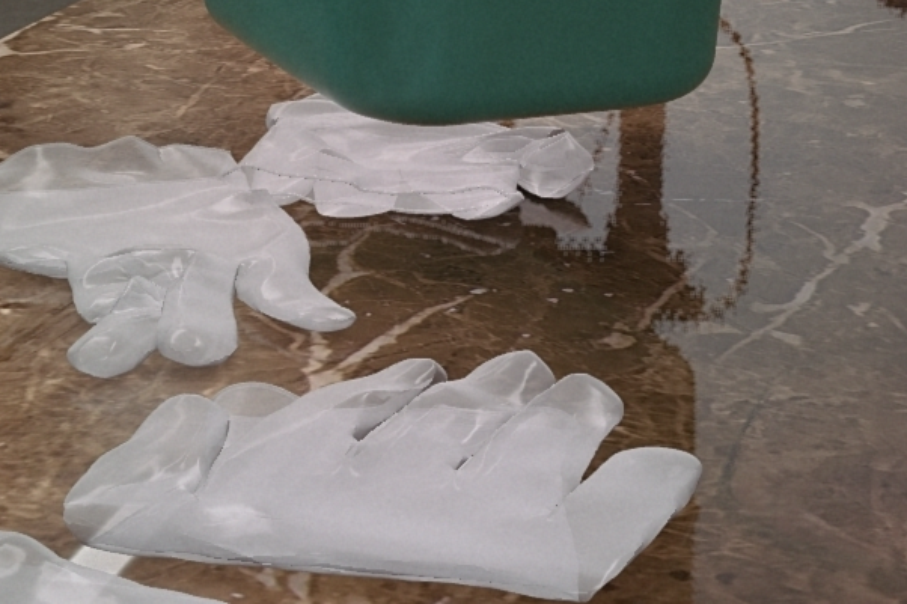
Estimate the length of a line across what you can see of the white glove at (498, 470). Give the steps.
Physical span ≈ 15.0 cm
Edge pixels: (135, 432), (694, 491)
Span in the image = √((694 − 135)² + (491 − 432)²) = 562 px
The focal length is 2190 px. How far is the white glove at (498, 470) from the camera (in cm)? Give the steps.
Distance from the camera = focal length × physical span ÷ span in the image = 2190 × 15.0 ÷ 562 = 58.5 cm
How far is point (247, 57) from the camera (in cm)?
110.8
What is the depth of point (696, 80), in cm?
80.3
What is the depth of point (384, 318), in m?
0.737
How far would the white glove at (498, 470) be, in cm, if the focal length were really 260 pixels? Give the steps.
Distance from the camera = focal length × physical span ÷ span in the image = 260 × 15.0 ÷ 562 = 6.9 cm
